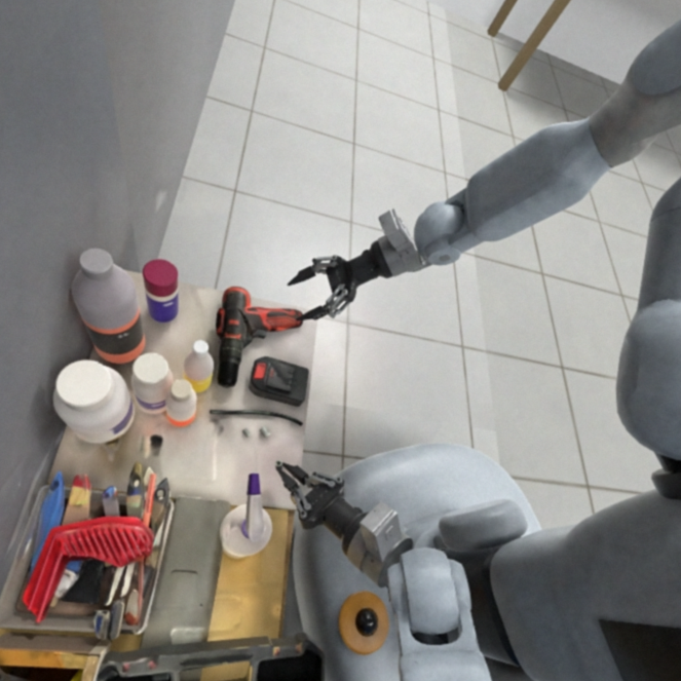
### Say how far pixel (339, 672) is from the tall bottle at (113, 316). [metres]
Just about 0.700 m.

### Find which of the white jar at (108, 409) and pixel (420, 109) lies farther from the camera.
Pixel (420, 109) lies farther out.

### Which object, pixel (305, 407) or the tall bottle at (113, 316), has more distance to the camera?
It's pixel (305, 407).

### closer one? pixel (597, 400) / pixel (339, 672)
pixel (339, 672)

### which is deeper pixel (69, 305) or pixel (437, 196)
Looks like pixel (437, 196).

### For this image, determine the depth of pixel (647, 641). [metres]
I'd say 0.372 m.

### Estimate the distance that separates pixel (69, 305) and the white jar at (108, 409). [metres]
Just about 0.162 m.

### What is the Euclidean distance between pixel (437, 196) and pixel (420, 109), in metres?
I'd say 0.533 m.

